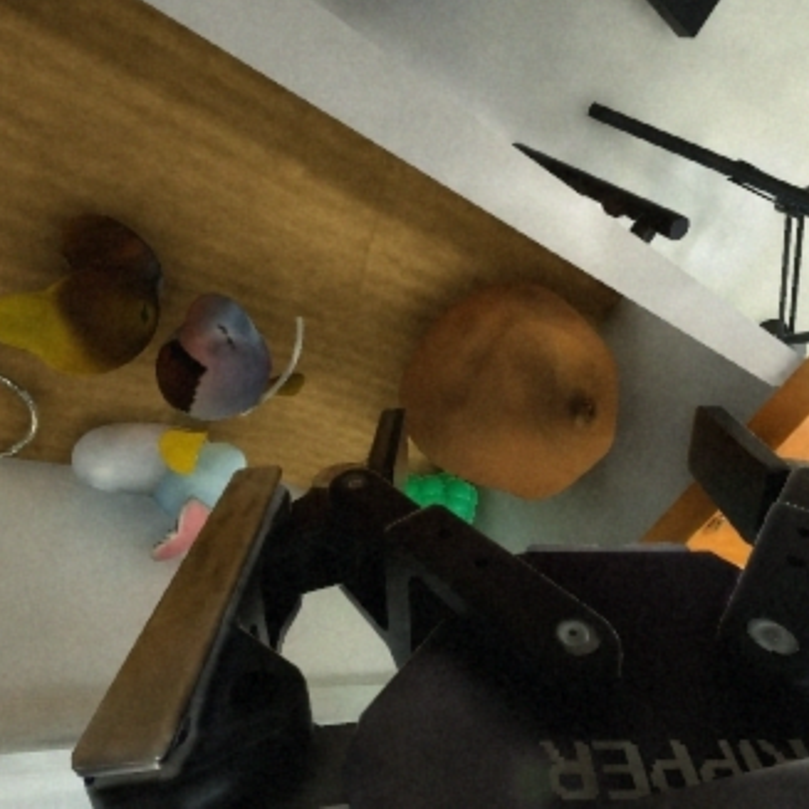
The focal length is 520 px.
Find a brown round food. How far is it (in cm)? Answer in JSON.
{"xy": [488, 369], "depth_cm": 16.3}
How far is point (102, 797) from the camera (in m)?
0.054
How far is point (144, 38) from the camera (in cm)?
12.6
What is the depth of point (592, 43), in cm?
64.1
